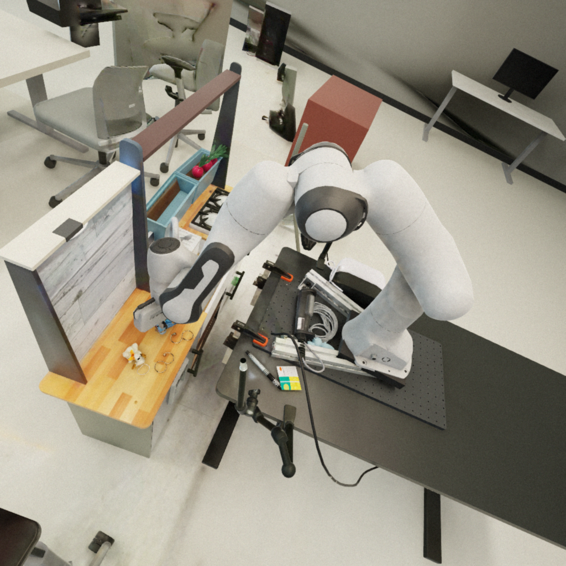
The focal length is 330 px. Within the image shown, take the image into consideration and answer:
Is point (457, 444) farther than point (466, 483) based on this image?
Yes

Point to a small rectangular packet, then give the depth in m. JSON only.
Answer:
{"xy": [286, 372], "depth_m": 0.905}

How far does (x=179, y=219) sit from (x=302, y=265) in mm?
495

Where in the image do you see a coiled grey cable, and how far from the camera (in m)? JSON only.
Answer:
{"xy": [331, 333], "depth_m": 1.013}

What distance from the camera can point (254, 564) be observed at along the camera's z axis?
1217mm

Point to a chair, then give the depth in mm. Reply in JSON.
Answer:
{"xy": [86, 107], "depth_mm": 1806}

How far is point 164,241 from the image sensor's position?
786 mm

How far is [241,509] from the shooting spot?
1308 mm

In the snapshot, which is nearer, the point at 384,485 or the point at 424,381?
the point at 424,381

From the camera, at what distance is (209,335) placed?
173.1cm

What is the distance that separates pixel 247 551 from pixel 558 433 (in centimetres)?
115.7

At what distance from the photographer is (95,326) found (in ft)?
3.04

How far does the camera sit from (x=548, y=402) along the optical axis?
115.3cm

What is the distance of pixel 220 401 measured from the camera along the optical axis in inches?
60.72

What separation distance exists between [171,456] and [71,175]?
183.3cm

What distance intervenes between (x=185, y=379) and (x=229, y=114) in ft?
3.61

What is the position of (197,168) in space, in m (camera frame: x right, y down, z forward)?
(-0.336, -0.452, 1.311)

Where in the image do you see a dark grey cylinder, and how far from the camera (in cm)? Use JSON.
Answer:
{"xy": [305, 304], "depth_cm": 101.6}

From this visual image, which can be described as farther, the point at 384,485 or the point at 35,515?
the point at 384,485

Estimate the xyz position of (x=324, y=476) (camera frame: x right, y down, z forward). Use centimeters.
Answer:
(18.6, 85.9, 147.9)

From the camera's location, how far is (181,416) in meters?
1.45
